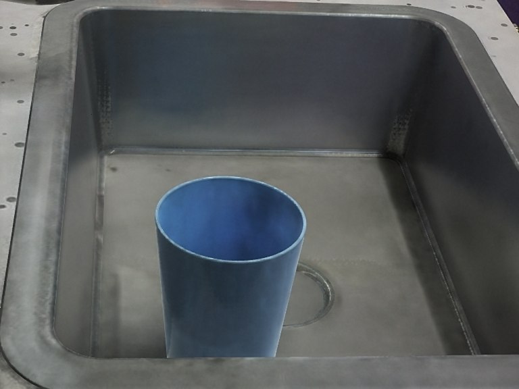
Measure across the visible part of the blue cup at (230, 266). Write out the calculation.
Real size: about 4.4 cm
Edge pixels: (158, 267), (296, 266)
Size in pixels = sqrt((296 - 158)^2 + (267 - 266)^2) = 138 px
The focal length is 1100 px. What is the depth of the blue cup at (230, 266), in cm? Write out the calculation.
Distance from the camera = focal length * real size / size in pixels = 1100 * 4.4 / 138 = 35.1 cm
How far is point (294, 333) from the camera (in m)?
0.410
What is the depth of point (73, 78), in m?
0.421
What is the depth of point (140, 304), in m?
0.417
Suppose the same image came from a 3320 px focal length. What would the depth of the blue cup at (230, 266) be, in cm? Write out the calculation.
Distance from the camera = focal length * real size / size in pixels = 3320 * 4.4 / 138 = 105.9 cm
